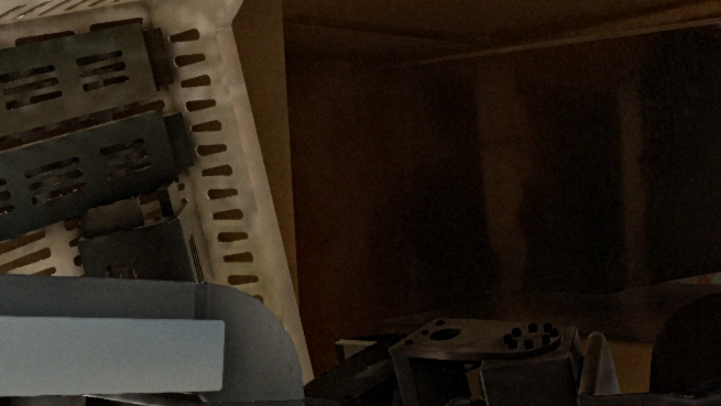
Question: What depth does the camera see the dark grey corner post located at (132, 239) at (centimeters)? Answer in JSON.
Answer: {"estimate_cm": 72.4}

Question: Please compute the straight-line distance between the surface at (591, 364) and the dark grey corner post located at (132, 239). Use centimeters. Answer in JSON.
Answer: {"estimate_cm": 36.1}

Question: Checking: how far is the surface at (591, 364) from my camera right now (centimeters)? Answer in JSON.
Answer: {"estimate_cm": 46.7}

Question: What depth would a depth sensor at the camera report for the surface at (719, 386) (centimeters)? Answer in JSON.
Answer: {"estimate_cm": 41.7}

Question: Check if the surface at (189, 272) is closer to camera than the surface at (489, 381). Answer in JSON.
Answer: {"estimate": false}

Question: The surface at (173, 347) is how far from the camera (centimeters)? Answer in JSON.
Answer: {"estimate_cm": 11.7}

Question: How far away from the viewer does the surface at (206, 311) sit (centimeters)? Answer in JSON.
Answer: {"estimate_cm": 14.0}

Question: Give me the range from the camera to the surface at (34, 35). Use centimeters. Answer in JSON.
Answer: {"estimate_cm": 71.5}

